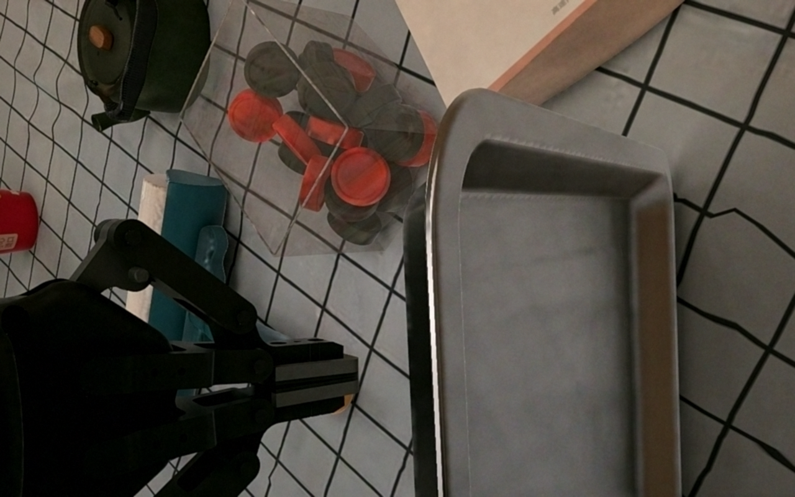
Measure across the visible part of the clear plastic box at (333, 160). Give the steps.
Real span ≈ 14.1 cm
Edge pixels: (216, 32), (398, 231)
Apparent span = √((398 − 216)² + (231 − 32)²) = 270 px
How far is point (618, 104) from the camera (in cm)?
37.2
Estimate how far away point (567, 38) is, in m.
0.341
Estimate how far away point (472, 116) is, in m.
0.145
